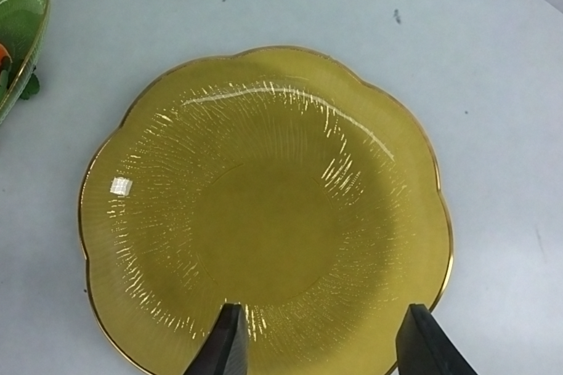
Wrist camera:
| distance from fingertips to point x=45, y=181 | 26 cm |
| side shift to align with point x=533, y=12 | 28 cm right |
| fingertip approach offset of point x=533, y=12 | 32 cm |
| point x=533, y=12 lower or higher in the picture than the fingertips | higher |
